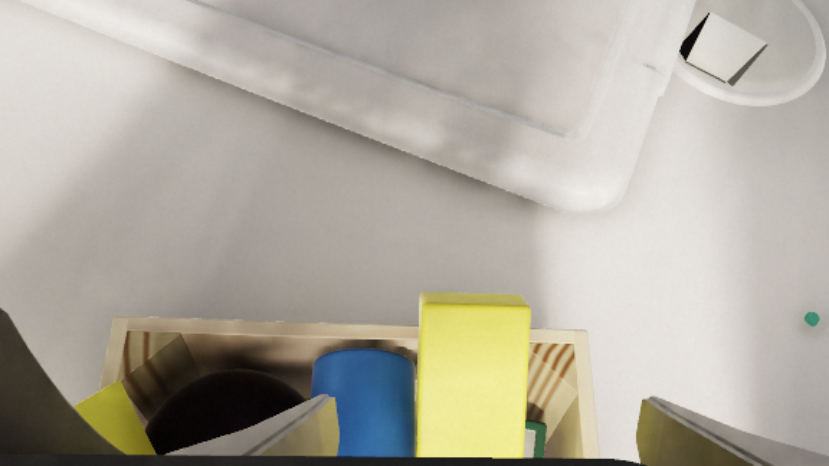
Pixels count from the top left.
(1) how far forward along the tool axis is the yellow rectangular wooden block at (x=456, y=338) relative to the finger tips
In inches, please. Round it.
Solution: 2
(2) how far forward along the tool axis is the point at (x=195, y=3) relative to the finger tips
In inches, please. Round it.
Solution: 9
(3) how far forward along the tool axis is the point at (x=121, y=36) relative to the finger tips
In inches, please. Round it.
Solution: 9
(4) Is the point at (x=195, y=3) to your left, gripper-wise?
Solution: yes
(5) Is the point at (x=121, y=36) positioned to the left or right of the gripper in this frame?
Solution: left
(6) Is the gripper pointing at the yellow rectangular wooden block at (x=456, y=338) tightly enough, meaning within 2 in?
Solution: yes
